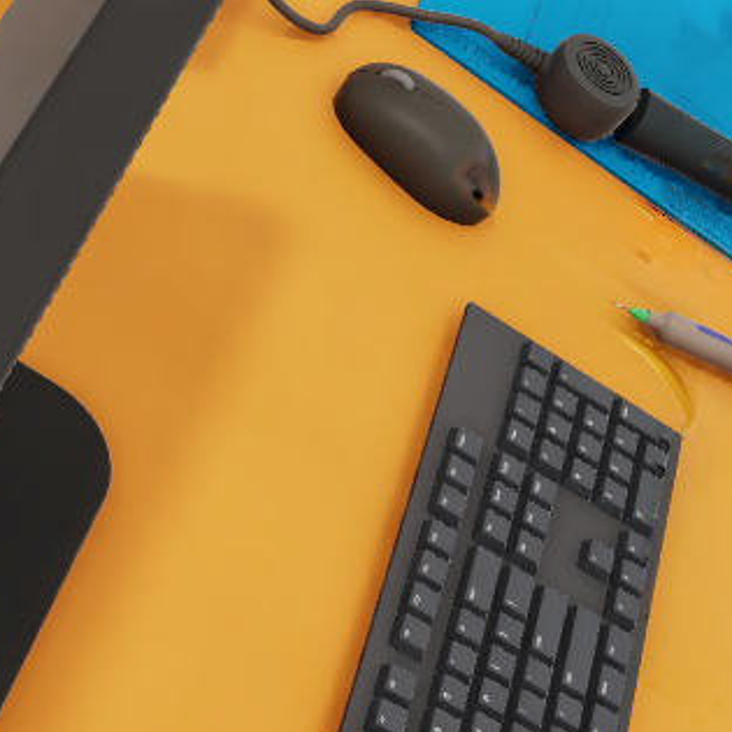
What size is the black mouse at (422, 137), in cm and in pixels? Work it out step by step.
Actual size ≈ 10.2 cm
Opposite edges: (352, 72), (496, 206)
Size in the image = √((496 − 352)² + (206 − 72)²) = 197 px
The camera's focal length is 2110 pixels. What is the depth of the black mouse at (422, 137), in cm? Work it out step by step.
Depth = focal length × actual size / size in the image = 2110 × 10.2 / 197 = 109.2 cm
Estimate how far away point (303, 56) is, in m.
1.112
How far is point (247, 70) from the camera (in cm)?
108.2
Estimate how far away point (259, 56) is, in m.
1.092
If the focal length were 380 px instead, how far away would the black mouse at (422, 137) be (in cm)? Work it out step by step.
Depth = focal length × actual size / size in the image = 380 × 10.2 / 197 = 19.7 cm
